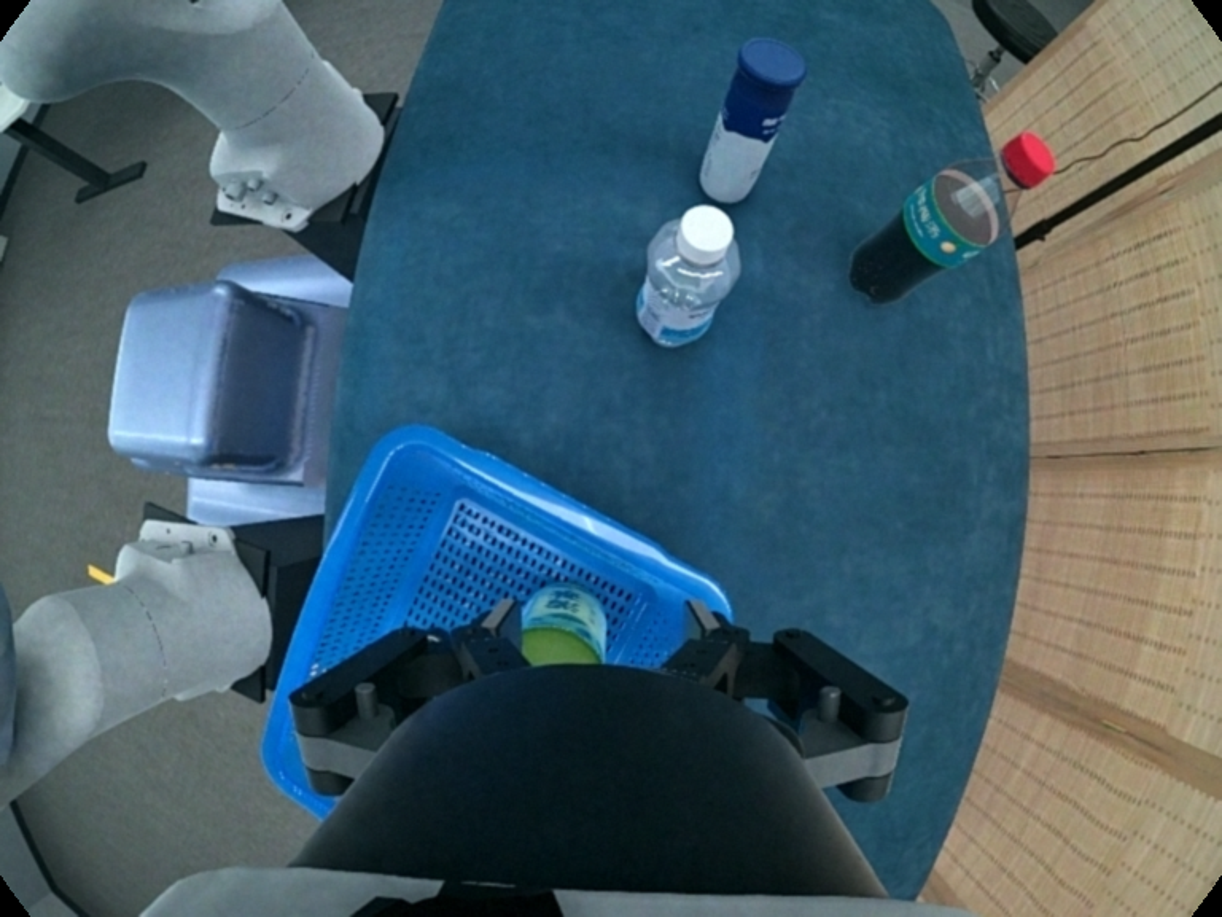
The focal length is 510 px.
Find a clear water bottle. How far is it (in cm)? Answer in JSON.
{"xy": [684, 296], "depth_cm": 29.7}
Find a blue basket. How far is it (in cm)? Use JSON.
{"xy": [446, 470], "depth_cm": 36.7}
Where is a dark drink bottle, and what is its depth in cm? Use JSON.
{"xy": [984, 209], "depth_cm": 23.6}
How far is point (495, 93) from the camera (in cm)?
43.1
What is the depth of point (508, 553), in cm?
41.7
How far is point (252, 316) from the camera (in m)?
0.456
